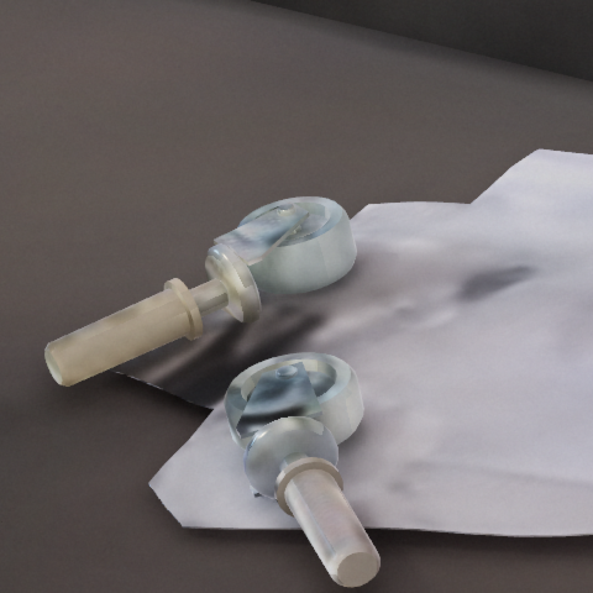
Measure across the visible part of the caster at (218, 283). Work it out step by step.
Actual span ≈ 11.2 cm
Edge pixels: (48, 369), (349, 218)
Apparent span = √((349 − 48)² + (369 − 218)²) = 337 px
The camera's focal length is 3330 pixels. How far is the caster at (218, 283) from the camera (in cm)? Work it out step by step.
Distance = focal length × actual span ÷ apparent span = 3330 × 11.2 ÷ 337 = 110.7 cm
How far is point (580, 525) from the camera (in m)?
0.926
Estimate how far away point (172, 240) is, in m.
1.158
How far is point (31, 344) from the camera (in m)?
1.099
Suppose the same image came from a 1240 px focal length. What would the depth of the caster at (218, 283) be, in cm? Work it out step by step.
Distance = focal length × actual span ÷ apparent span = 1240 × 11.2 ÷ 337 = 41.2 cm
